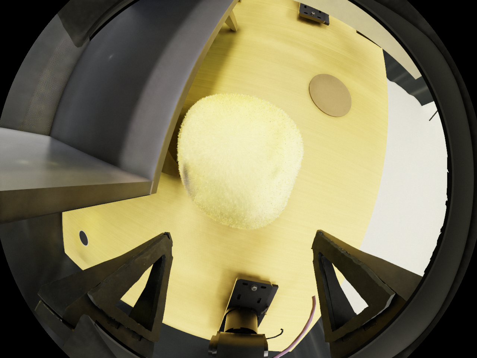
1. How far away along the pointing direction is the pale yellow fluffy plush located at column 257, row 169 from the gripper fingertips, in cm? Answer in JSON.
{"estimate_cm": 9.4}
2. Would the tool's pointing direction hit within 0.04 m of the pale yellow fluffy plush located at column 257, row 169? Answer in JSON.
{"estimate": true}
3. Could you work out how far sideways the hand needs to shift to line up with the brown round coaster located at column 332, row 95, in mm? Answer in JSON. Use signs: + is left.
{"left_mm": -186}
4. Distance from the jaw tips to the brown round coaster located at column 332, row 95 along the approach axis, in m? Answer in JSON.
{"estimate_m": 0.261}
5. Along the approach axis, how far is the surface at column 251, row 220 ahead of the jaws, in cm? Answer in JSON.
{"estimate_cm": 8.9}
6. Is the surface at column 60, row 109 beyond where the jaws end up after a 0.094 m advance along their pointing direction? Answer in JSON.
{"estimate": true}
